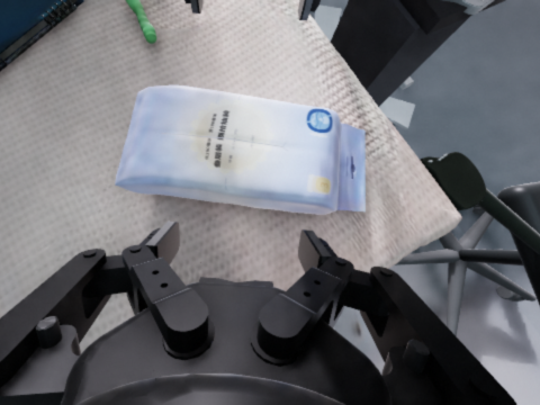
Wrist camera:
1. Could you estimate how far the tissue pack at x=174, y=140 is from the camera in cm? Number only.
19.3
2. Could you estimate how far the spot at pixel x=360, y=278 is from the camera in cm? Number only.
10.8
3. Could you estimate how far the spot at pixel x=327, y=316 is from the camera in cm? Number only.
9.0
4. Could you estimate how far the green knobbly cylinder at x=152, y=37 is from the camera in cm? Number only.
27.0
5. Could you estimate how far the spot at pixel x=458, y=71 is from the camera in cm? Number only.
135.2
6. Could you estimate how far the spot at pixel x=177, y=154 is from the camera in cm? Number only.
19.1
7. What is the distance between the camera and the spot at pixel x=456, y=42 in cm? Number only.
139.4
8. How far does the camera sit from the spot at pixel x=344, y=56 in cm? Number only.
47.7
